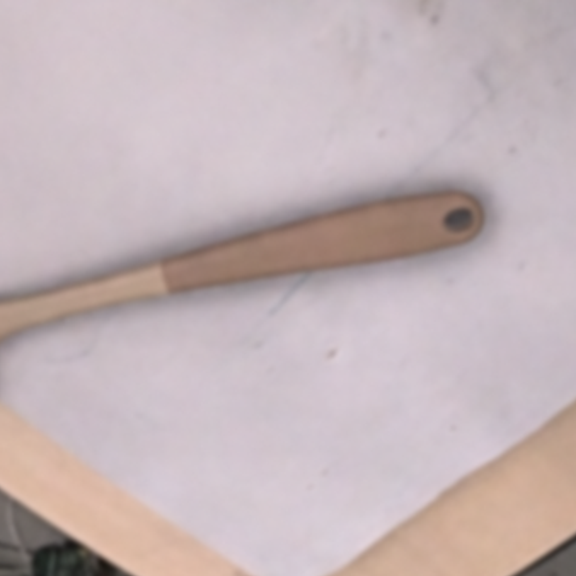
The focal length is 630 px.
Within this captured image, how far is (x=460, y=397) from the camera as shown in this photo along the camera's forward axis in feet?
0.921

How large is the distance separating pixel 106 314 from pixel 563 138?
0.673 ft

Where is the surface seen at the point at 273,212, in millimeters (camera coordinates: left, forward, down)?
(6, 252, -30)

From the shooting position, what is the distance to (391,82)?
0.230 meters

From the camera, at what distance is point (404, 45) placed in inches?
8.81

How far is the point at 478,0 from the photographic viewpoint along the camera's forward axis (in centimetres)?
21.5

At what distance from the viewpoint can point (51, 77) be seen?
0.234 m

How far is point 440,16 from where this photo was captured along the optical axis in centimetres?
21.8

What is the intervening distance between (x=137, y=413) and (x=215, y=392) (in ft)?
0.135

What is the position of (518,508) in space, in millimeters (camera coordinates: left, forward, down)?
(-133, 331, 124)

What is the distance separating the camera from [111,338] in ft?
0.913

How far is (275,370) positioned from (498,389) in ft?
0.338

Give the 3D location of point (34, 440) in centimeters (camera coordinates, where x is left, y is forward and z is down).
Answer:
(14.3, 32.9, 8.1)

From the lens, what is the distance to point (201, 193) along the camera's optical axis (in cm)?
25.1

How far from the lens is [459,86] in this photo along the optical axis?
0.228m

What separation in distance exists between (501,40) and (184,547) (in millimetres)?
318
